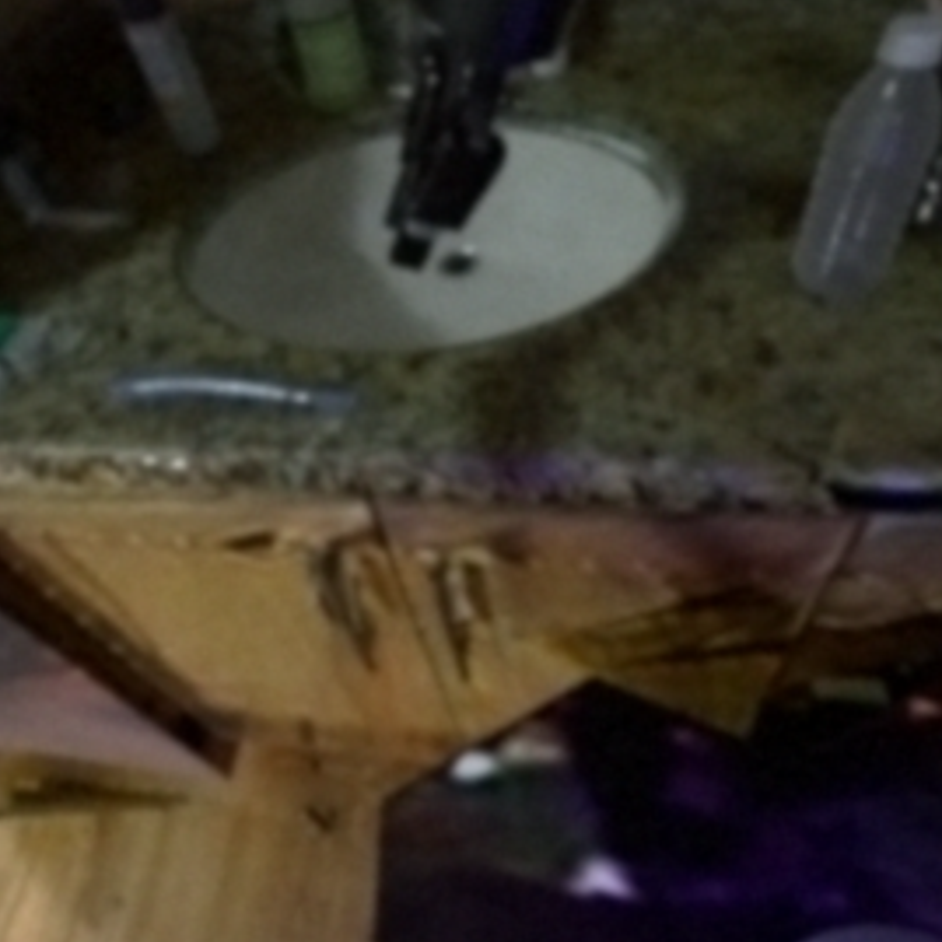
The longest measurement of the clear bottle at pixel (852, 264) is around 136 millimetres.
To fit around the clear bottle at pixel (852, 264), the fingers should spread 52 millimetres.
